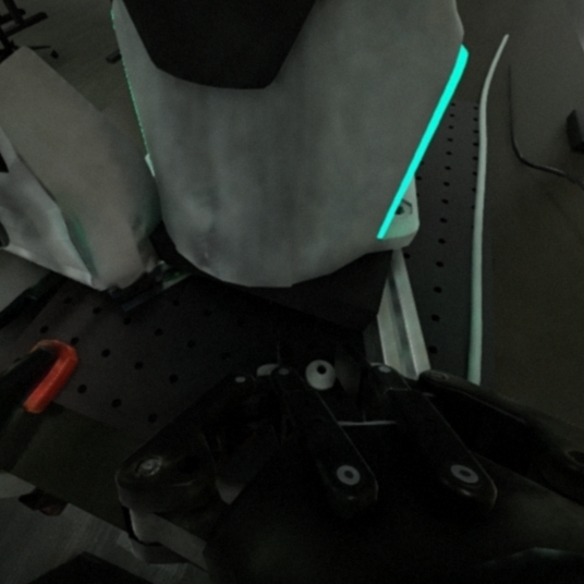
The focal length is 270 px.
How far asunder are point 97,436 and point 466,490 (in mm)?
185

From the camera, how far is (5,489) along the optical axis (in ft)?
0.42

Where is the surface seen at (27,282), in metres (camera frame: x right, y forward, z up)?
(-0.221, 0.193, 0.005)

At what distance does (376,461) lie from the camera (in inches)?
2.67

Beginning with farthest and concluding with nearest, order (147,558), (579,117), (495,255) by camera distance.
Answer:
(579,117)
(495,255)
(147,558)

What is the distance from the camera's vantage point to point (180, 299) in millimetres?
187

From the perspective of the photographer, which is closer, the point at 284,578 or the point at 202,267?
the point at 284,578

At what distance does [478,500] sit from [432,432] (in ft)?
0.06

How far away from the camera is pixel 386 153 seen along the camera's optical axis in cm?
12.0

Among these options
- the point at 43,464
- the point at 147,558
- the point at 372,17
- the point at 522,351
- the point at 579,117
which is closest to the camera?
the point at 147,558

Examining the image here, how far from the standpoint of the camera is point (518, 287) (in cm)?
24.2

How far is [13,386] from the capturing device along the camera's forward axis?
0.386ft

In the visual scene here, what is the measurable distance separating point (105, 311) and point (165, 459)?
0.520ft

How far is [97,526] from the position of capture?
0.68m

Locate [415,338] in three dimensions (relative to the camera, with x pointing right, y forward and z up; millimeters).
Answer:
(67, 160, -30)

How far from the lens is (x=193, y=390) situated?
15.1cm

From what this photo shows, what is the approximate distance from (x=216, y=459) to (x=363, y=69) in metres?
0.13

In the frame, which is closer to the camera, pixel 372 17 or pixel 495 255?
pixel 372 17

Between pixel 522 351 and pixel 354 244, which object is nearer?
pixel 354 244

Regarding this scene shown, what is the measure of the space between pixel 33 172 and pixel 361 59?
0.11 meters

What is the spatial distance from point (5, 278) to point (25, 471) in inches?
6.24

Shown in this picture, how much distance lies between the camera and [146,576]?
2.098 ft

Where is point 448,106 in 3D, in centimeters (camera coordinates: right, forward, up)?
(17.3, 37.4, 20.9)
